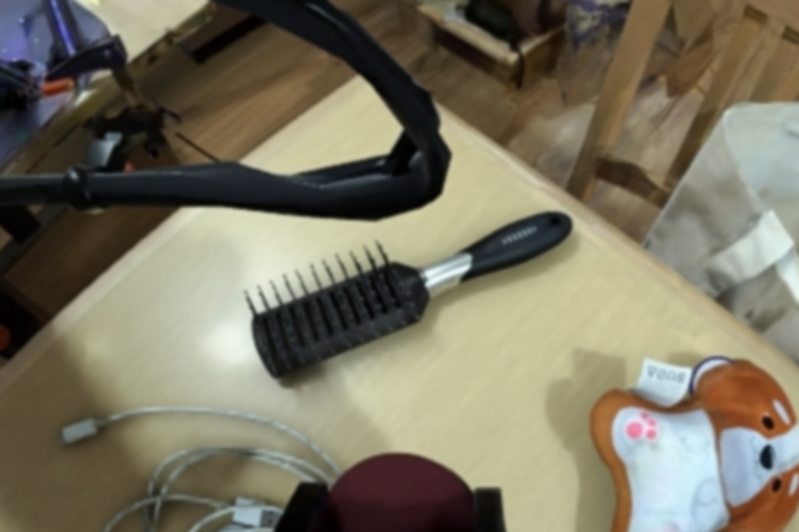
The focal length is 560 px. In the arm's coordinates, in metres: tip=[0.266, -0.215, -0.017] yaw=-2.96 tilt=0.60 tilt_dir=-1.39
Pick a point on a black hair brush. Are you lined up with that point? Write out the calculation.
Black hair brush: pixel (269, 335)
Where the gripper would land if lowered straight down: (417, 520)
Gap right in the image ~ -0.103 m
Gap up in the image ~ 0.110 m
Image right, in the arm's axes = (cos(yaw), sin(yaw)) = (cos(-2.96), sin(-2.96)) = (-0.984, -0.181)
Image up, in the arm's axes = (-sin(yaw), cos(yaw)) = (0.181, -0.984)
Move = gap right * image right + gap up * image up = -0.103 * (-0.984, -0.181) + 0.110 * (0.181, -0.984) = (0.121, -0.090) m
New position = tip + move = (0.266, -0.215) + (0.121, -0.090) = (0.387, -0.305) m
Length of the move = sqrt(0.121**2 + (-0.090)**2) = 0.151 m
Lined up (within 0.02 m)? 0.151 >= 0.02, so no
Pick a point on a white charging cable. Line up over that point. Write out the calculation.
White charging cable: pixel (85, 427)
Where the gripper would land if lowered straight down: (417, 520)
Gap right in the image ~ -0.231 m
Gap up in the image ~ 0.034 m
Image right, in the arm's axes = (cos(yaw), sin(yaw)) = (cos(-2.96), sin(-2.96)) = (-0.984, -0.181)
Image up, in the arm's axes = (-sin(yaw), cos(yaw)) = (0.181, -0.984)
Move = gap right * image right + gap up * image up = -0.231 * (-0.984, -0.181) + 0.034 * (0.181, -0.984) = (0.233, 0.008) m
New position = tip + move = (0.266, -0.215) + (0.233, 0.008) = (0.499, -0.207) m
Length of the move = sqrt(0.233**2 + 0.008**2) = 0.233 m
Lined up before the move (within 0.02 m)? 0.233 >= 0.02, so no
